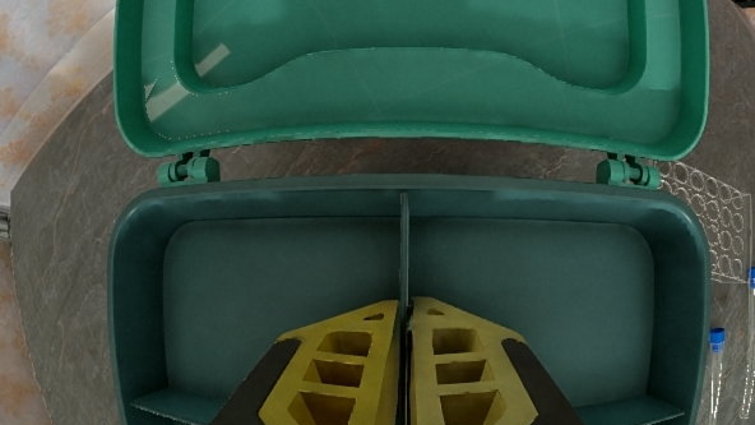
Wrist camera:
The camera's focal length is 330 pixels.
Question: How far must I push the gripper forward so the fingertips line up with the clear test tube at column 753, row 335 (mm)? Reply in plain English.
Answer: Close to 44 mm.

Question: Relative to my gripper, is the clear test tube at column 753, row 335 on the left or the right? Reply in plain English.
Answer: Right.

